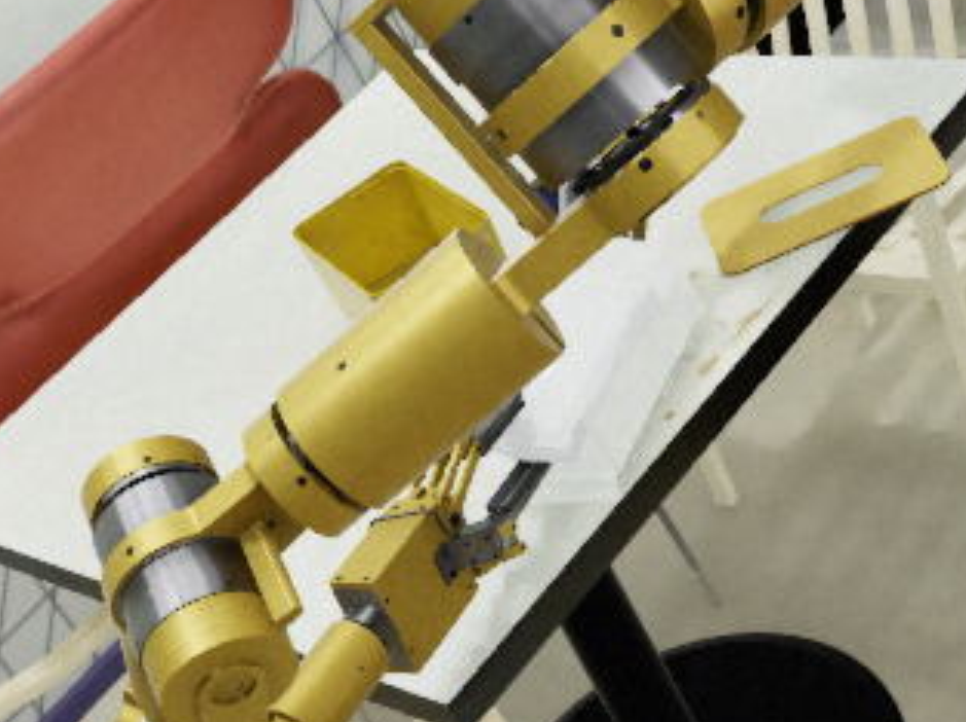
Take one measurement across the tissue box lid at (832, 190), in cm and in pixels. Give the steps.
Real size ~ 20.7 cm
Opposite edges: (710, 244), (934, 146)
Size in pixels = sqrt((934 - 710)**2 + (244 - 146)**2) = 244 px
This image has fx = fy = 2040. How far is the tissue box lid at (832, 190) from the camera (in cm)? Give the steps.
Depth = focal length * real size / size in pixels = 2040 * 20.7 / 244 = 173.1 cm
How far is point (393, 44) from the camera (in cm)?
98.1
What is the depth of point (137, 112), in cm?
216.0
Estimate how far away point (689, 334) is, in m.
1.68
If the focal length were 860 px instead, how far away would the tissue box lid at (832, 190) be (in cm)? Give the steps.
Depth = focal length * real size / size in pixels = 860 * 20.7 / 244 = 73.0 cm
